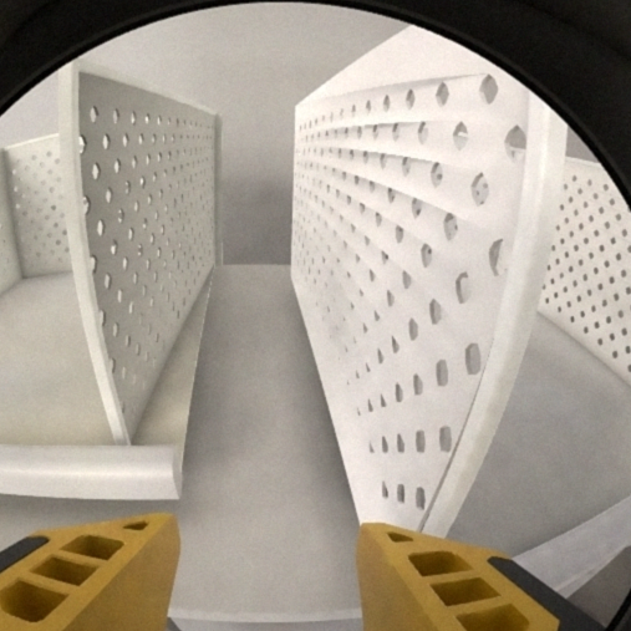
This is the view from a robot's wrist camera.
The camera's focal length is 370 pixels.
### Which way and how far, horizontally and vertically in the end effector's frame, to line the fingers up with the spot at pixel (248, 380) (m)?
You'd move 0.026 m left and 0.042 m down.

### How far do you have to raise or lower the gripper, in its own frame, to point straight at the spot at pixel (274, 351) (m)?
The gripper should go 0.031 m down.

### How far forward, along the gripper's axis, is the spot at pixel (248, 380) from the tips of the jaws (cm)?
The spot at pixel (248, 380): 21.3 cm.

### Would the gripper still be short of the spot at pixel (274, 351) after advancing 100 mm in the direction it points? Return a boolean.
true

